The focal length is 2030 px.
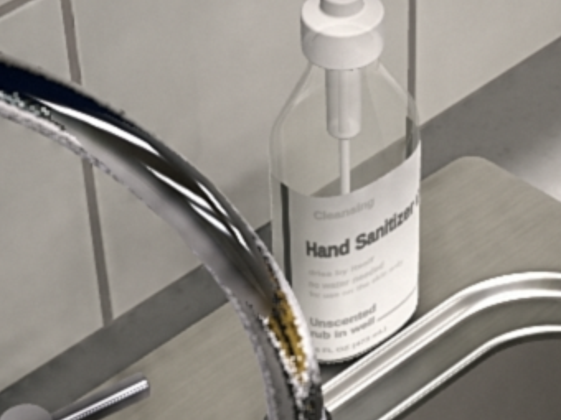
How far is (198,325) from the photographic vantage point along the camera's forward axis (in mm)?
965

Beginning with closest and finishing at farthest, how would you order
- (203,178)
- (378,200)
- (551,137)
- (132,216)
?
(203,178), (378,200), (132,216), (551,137)

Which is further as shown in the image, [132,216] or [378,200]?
[132,216]

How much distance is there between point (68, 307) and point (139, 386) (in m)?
0.10

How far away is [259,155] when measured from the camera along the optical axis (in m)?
0.98

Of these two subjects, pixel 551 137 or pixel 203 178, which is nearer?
pixel 203 178

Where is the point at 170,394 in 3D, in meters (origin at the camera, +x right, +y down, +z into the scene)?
(-0.050, 0.084, 0.926)

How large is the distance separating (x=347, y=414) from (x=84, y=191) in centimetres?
15.7

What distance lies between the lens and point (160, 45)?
2.936ft

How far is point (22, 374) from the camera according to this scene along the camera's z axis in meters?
0.94

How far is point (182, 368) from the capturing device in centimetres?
93.9

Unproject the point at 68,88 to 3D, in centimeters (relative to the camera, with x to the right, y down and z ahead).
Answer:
(-5.9, -3.4, 57.0)

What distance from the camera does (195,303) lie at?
978 millimetres

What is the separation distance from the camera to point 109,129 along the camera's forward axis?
1.863ft

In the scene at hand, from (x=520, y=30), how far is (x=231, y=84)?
0.21m

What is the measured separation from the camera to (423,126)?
3.512 feet

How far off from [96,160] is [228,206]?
4.0 centimetres
